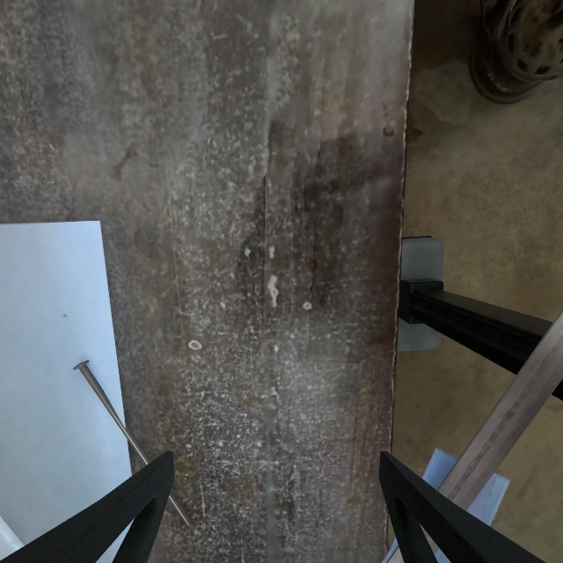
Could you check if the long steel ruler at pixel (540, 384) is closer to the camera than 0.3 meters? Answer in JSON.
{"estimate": true}

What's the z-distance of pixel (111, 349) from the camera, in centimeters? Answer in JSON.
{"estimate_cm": 16.9}

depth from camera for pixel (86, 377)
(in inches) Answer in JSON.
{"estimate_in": 6.7}

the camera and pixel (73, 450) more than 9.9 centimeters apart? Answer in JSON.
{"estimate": true}

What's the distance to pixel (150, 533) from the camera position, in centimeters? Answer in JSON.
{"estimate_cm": 8.7}

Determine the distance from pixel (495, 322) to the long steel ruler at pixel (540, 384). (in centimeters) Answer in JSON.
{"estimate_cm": 47.7}

